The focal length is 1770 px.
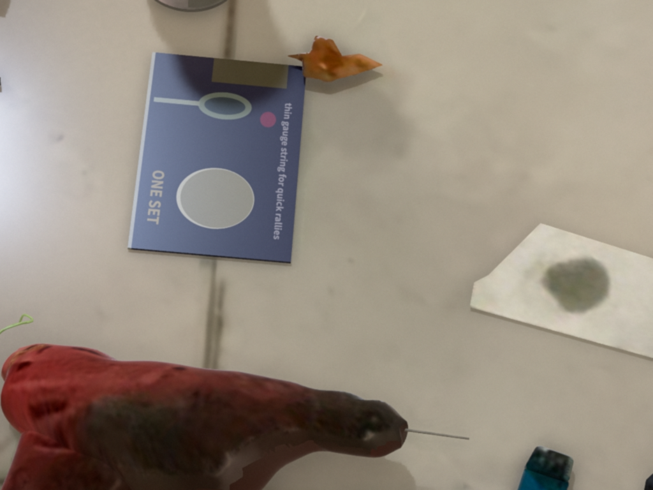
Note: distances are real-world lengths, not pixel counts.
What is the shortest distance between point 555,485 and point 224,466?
18.6 cm

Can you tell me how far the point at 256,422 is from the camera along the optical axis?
36.03 inches

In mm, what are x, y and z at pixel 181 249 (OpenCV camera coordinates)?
(-83, 3, 1013)

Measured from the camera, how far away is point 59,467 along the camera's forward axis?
2.985ft

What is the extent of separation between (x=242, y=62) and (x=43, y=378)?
0.25 meters

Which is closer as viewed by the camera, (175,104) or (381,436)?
(381,436)

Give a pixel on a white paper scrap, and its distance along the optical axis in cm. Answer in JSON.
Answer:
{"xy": [564, 283], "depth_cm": 102.6}

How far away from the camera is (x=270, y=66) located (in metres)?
1.07

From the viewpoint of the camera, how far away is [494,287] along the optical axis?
102.1 cm

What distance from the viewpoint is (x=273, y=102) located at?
1060 millimetres

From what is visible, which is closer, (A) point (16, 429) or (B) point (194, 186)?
(A) point (16, 429)

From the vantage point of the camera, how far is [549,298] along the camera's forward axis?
40.20 inches

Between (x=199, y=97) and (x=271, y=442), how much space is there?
240 mm

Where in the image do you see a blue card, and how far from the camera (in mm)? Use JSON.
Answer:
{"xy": [234, 167], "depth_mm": 1039}

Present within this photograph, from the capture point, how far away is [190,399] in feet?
3.00

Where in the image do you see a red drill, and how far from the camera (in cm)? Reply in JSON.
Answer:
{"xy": [132, 411], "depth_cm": 90.8}

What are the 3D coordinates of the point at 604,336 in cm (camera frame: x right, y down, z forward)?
(15.9, 5.2, 101.4)

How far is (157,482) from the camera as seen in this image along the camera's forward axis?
0.91 meters

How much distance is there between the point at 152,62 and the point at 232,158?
3.15 inches
